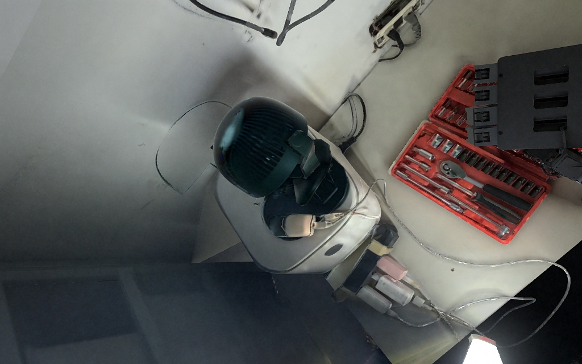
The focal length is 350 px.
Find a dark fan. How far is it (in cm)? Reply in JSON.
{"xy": [254, 163], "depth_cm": 44.8}
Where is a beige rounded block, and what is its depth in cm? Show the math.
Pixel: (304, 222)
Edge pixels: (307, 213), (308, 236)
Span in the image = sqrt((308 - 307)^2 + (236 - 213)^2) = 23 px
Real span: about 3.6 cm
Depth = focal length * real span / span in the image = 350 * 3.6 / 23 = 54.8 cm
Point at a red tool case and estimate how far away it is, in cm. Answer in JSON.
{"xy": [441, 125], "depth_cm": 67.6}
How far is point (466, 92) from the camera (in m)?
0.67
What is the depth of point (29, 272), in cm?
59.2
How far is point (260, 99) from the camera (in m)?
0.47
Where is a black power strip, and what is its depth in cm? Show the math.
Pixel: (354, 278)
Edge pixels: (343, 300), (391, 224)
Span in the image = sqrt((391 - 343)^2 + (300 - 224)^2) = 90 px
Real span: about 18.6 cm
Depth = focal length * real span / span in the image = 350 * 18.6 / 90 = 72.3 cm
